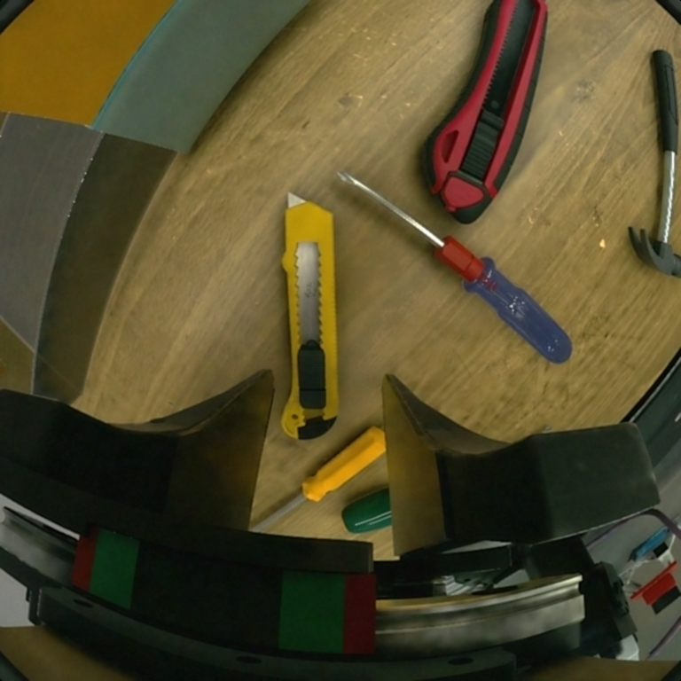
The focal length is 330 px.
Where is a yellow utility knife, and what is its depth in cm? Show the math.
Pixel: (318, 402)
Opposite edges: (290, 316), (335, 316)
Apparent size = 335 - 290 = 45 px
True size ≈ 2.2 cm
Depth = focal length * true size / apparent size = 330 * 2.2 / 45 = 16.1 cm
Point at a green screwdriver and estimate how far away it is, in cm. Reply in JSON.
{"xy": [364, 512], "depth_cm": 19.7}
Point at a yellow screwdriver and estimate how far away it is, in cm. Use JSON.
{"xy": [348, 456], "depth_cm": 18.9}
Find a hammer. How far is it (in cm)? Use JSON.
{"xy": [665, 259], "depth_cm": 13.7}
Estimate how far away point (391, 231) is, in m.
0.153
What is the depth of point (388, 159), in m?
0.139
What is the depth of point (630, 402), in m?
0.197
